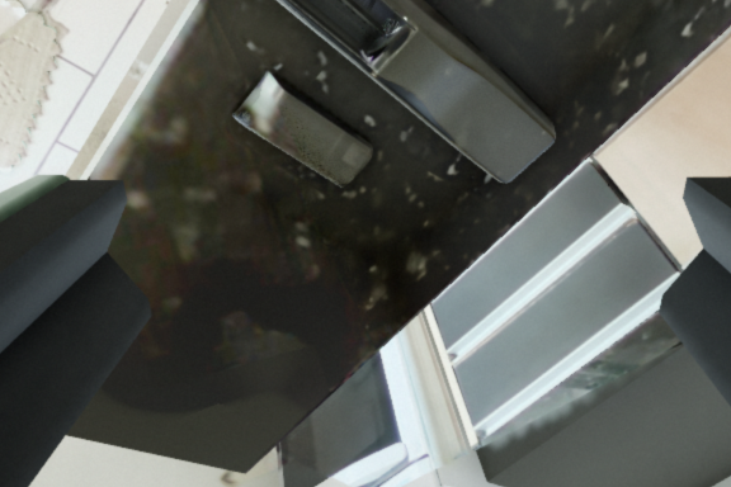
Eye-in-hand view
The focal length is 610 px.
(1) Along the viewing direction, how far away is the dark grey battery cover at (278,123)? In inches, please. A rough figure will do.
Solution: 14 in
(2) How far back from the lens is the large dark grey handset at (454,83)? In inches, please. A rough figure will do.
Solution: 13 in
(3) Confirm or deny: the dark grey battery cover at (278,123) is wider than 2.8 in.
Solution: no
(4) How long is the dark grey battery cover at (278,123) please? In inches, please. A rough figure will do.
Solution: 3 in
